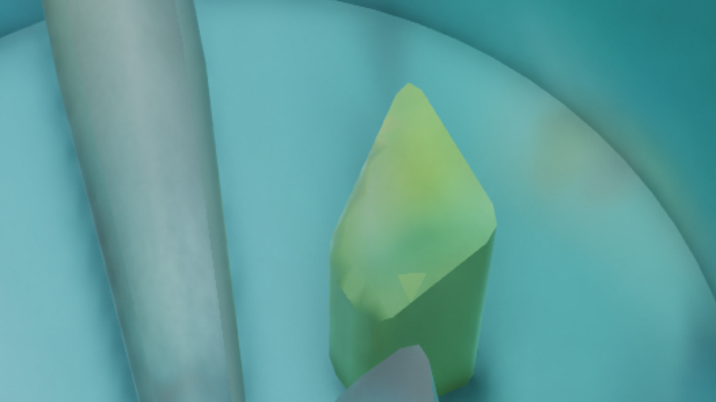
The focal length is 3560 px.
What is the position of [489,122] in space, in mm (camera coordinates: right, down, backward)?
(21, -12, -569)

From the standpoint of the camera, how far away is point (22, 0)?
22.33 inches

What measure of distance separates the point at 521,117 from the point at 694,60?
0.041 meters

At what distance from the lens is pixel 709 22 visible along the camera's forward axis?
1.739 feet

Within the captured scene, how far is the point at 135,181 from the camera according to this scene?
1.607ft

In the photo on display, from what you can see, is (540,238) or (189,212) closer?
(189,212)

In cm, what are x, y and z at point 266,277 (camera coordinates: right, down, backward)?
(-1.4, 1.2, -55.5)

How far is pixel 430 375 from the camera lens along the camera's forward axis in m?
0.482

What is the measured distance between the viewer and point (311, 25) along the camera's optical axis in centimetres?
57.5

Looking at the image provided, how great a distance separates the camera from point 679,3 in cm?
53.4

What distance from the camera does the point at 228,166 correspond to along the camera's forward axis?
0.563 meters

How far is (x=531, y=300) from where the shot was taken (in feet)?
1.822

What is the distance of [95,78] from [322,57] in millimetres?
84

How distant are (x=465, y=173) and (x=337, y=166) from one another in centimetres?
6.2

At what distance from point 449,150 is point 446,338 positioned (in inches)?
1.38

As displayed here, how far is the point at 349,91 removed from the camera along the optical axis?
1.871ft

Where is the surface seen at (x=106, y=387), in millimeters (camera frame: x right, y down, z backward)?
(-39, 29, -546)
